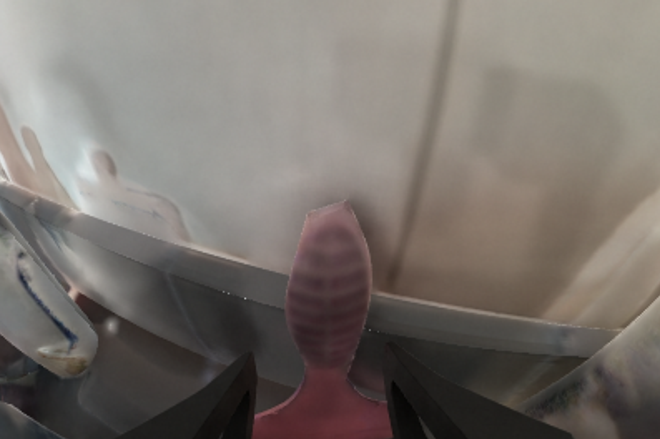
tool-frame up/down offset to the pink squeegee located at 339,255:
Up 4 cm
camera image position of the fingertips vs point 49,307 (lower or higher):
Lower
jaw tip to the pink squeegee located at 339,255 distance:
4 cm
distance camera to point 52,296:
16 cm
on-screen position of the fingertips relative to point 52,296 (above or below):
Below
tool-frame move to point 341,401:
Right 1 cm, down 6 cm and forward 3 cm
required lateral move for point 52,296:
Left
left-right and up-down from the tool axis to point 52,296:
Left 19 cm and down 2 cm
